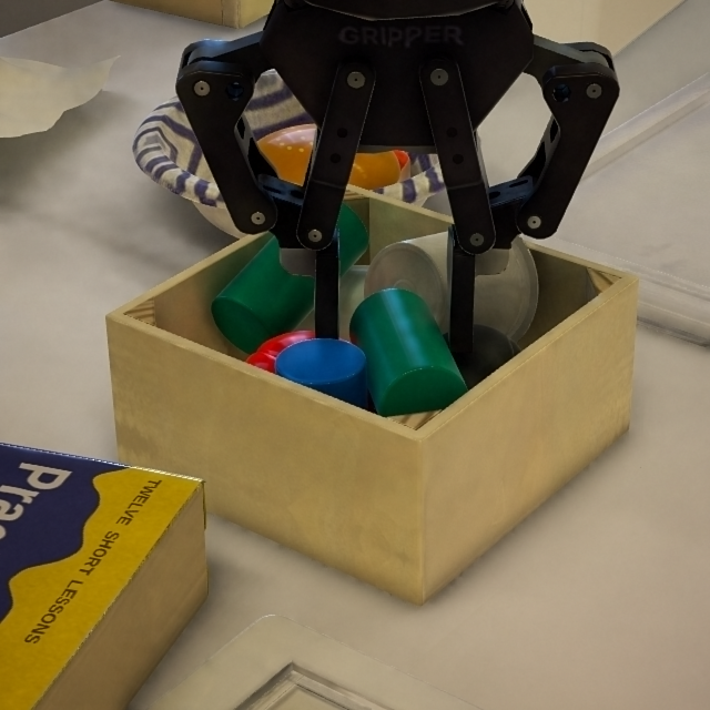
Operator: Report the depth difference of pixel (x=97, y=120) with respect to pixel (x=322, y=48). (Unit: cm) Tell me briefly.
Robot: Just about 36.5 centimetres.
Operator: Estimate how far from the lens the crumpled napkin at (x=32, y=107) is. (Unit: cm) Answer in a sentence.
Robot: The crumpled napkin at (x=32, y=107) sits about 91.7 centimetres away.
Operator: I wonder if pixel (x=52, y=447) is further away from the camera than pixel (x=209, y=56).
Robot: yes
